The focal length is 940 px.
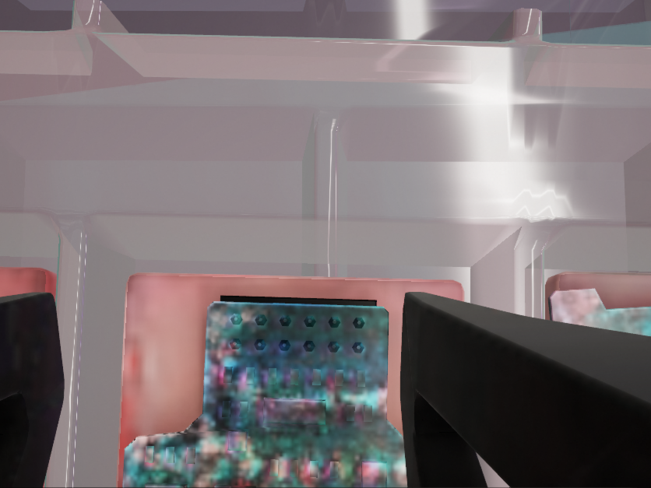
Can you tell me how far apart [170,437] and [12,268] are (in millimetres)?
41

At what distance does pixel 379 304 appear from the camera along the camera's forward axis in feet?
0.524

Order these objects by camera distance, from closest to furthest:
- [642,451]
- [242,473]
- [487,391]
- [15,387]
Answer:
[642,451] < [487,391] < [15,387] < [242,473]

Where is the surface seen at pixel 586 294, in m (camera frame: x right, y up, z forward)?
(0.043, -0.008, 0.154)

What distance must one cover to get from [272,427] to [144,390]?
2.4 cm

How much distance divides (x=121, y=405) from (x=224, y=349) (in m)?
0.021

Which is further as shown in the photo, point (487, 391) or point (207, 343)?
point (207, 343)

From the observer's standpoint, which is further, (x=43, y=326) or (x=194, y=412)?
(x=194, y=412)

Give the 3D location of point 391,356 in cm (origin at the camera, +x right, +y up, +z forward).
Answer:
(1.1, -1.9, 15.9)

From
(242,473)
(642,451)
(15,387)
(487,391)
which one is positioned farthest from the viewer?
(242,473)

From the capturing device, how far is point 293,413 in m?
0.150

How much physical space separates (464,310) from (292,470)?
7.3cm

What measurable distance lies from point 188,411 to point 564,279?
6.8 centimetres

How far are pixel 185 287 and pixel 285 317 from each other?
0.063ft

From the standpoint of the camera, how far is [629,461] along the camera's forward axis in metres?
0.041

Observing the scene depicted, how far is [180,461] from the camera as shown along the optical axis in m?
0.150

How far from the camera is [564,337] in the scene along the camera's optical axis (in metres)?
0.064

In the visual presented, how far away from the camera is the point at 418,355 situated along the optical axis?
9.7 centimetres

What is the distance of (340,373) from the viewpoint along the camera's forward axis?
5.96 inches

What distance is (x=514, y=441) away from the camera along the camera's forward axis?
6.0 centimetres

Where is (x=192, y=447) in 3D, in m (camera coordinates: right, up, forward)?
(-0.021, -0.033, 0.149)

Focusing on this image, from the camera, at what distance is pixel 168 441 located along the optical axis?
0.493ft

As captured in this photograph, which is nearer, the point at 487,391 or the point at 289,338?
the point at 487,391
